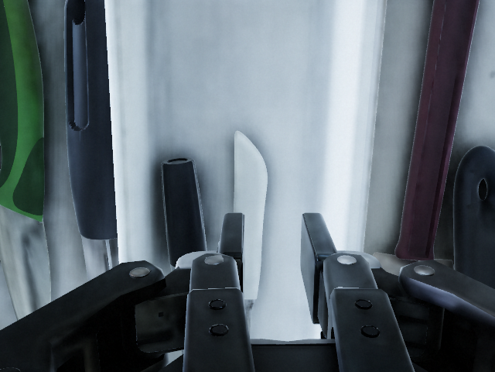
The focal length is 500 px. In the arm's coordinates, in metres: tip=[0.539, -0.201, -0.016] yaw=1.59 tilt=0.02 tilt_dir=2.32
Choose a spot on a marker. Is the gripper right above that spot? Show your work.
Marker: pixel (179, 206)
Where the gripper would land: (263, 186)
Error right in the picture ~ -0.039 m
Error up in the picture ~ -0.006 m
Picture right, in the arm's axes = (cos(yaw), sin(yaw)) = (cos(1.59), sin(1.59)) = (-0.019, 1.000)
Picture up, in the arm's axes = (-sin(yaw), cos(yaw)) = (-1.000, -0.019)
Move = error right * picture right + error up * picture up = -0.039 * (-0.019, 1.000) + (-0.006) * (-1.000, -0.019) = (0.007, -0.039) m
New position = tip + move = (0.539, -0.201) + (0.007, -0.039) = (0.546, -0.240) m
Distance to move = sqrt(0.007**2 + (-0.039)**2) = 0.040 m
Lined up (within 0.02 m)? 0.040 >= 0.02, so no
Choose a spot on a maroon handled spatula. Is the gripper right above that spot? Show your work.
Maroon handled spatula: pixel (435, 158)
Where the gripper would land: (263, 186)
Error right in the picture ~ 0.080 m
Error up in the picture ~ 0.013 m
Picture right, in the arm's axes = (cos(yaw), sin(yaw)) = (cos(1.59), sin(1.59)) = (-0.019, 1.000)
Picture up, in the arm's axes = (-sin(yaw), cos(yaw)) = (-1.000, -0.019)
Move = error right * picture right + error up * picture up = 0.080 * (-0.019, 1.000) + 0.013 * (-1.000, -0.019) = (-0.015, 0.080) m
New position = tip + move = (0.539, -0.201) + (-0.015, 0.080) = (0.524, -0.121) m
Distance to move = sqrt((-0.015)**2 + 0.080**2) = 0.081 m
Lined up (within 0.02 m)? 0.081 >= 0.02, so no
